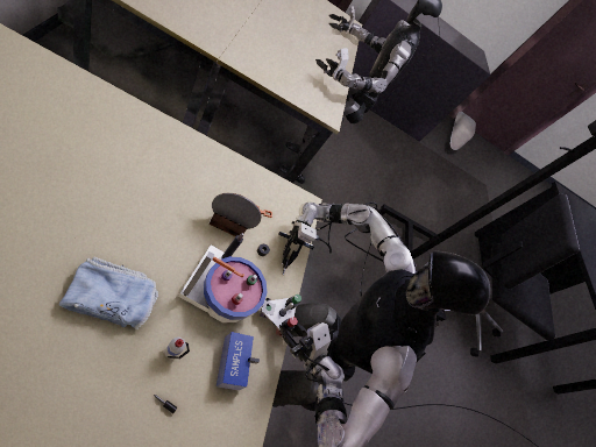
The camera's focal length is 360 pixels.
### For the disc seen at (249, 215) and the box seen at (235, 352), whose distance to the camera is larger? Reply in plain English.
I'd go with the disc.

### The surface at (154, 265) and the bottle seen at (181, 342): which is further from the camera? Reply in plain English.
I think the surface at (154, 265).

### distance camera the blue folded towel seen at (121, 299)
No need to be exact. Reply in plain English.
About 80 cm from the camera.

### How far does the surface at (23, 270) lie from the point of view of this shot? No need to be exact. Reply in plain English.
Its depth is about 78 cm.

### the camera and the surface at (442, 323) less than 100 cm apart?
Nope

